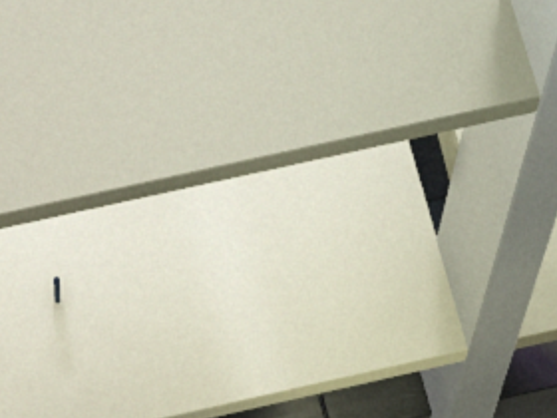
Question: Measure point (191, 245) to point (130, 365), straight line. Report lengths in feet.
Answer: About 0.3 ft

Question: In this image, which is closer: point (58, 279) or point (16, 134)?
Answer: Point (16, 134)

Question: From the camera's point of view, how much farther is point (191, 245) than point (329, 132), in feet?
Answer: About 1.4 ft

